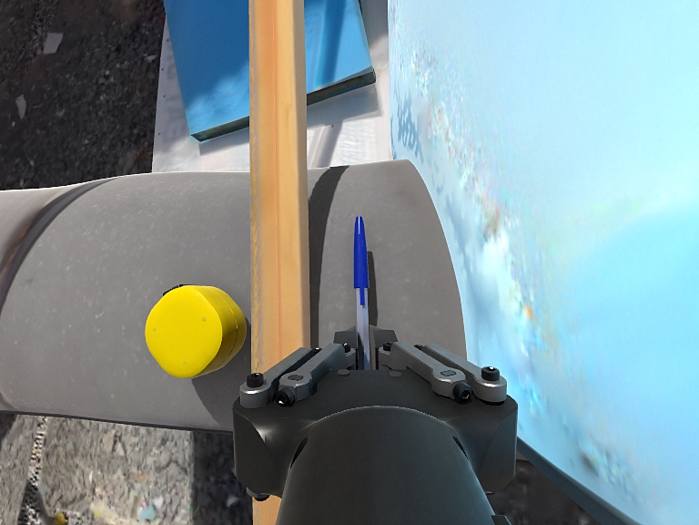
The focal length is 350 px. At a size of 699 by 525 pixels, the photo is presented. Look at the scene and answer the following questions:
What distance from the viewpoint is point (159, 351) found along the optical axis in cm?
24.2

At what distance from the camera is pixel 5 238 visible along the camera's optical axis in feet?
1.183

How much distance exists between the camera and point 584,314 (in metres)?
0.123

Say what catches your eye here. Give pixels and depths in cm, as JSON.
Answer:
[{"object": "yellow tape measure", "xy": [213, 331], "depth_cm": 23.4}, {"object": "wooden plank", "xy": [285, 70], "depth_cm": 23.4}, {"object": "pen", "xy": [363, 345], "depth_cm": 22.1}]

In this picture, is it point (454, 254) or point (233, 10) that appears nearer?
point (454, 254)

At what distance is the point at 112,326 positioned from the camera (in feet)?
1.001

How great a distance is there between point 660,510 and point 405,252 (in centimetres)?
18.1

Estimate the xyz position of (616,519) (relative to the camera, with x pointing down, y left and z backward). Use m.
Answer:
(0.089, -0.092, -0.121)

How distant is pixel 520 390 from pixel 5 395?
461 millimetres

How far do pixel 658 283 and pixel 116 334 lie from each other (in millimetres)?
360

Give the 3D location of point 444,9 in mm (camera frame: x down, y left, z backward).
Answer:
(-156, -59, -216)

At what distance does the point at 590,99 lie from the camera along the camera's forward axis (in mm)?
120

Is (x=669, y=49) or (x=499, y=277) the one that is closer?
(x=669, y=49)

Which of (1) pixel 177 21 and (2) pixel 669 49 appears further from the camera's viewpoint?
(1) pixel 177 21

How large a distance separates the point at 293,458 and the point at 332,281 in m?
0.177

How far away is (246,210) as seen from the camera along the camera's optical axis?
312mm

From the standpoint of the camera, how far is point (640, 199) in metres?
0.106

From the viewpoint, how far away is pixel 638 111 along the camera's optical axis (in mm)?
107
